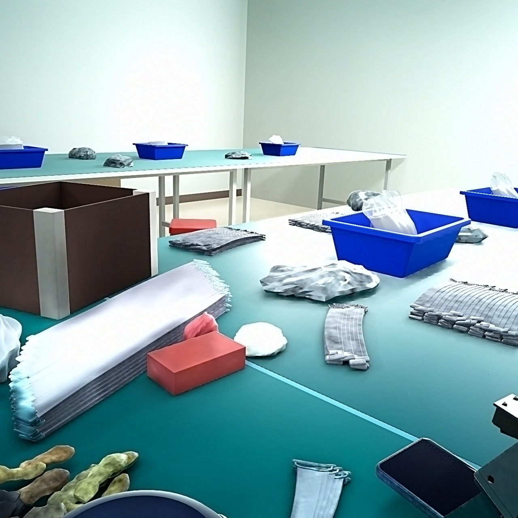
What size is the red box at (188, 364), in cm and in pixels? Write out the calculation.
Physical size ~ 13.8 cm
Opposite edges: (150, 377), (245, 346)
Apparent size = sqrt((245 - 150)**2 + (377 - 346)**2) = 100 px
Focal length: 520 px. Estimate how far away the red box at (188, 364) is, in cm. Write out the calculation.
Distance = focal length * physical size / apparent size = 520 * 13.8 / 100 = 71.8 cm
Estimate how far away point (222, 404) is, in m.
0.661
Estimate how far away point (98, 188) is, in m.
1.177
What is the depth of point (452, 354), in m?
0.832
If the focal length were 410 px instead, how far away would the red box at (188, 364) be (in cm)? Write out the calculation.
Distance = focal length * physical size / apparent size = 410 * 13.8 / 100 = 56.6 cm
